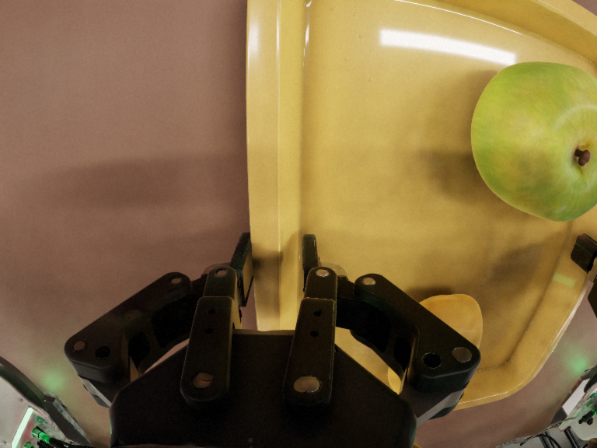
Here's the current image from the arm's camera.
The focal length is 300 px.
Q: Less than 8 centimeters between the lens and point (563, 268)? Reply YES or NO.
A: NO
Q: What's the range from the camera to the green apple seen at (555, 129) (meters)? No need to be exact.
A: It's 0.08 meters away.
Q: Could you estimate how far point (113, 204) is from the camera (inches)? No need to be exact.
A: About 7 inches from the camera.
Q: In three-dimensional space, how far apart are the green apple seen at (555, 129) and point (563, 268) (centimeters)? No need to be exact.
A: Estimated: 17 centimeters.
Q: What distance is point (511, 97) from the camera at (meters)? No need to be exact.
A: It's 0.10 meters away.
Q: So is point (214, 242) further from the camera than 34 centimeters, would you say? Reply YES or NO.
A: NO
